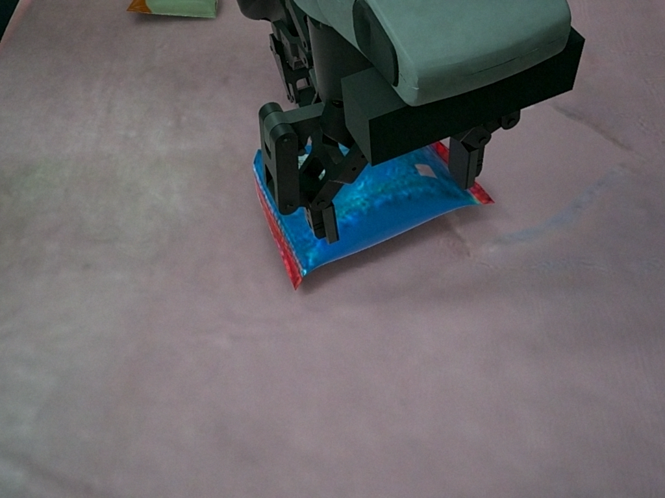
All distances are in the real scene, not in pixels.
d(the spot at (543, 59), the spot at (438, 159)): 30.8 cm.
camera-to-spot at (291, 124) distance: 33.0 cm.
further back: the spot at (543, 59) or the spot at (267, 199): The spot at (267, 199).
depth separation the spot at (553, 37) to the spot at (275, 160): 10.1 cm.
the spot at (438, 159) depth: 54.8 cm.
sensor-to-spot at (292, 6) distance: 50.1 cm.
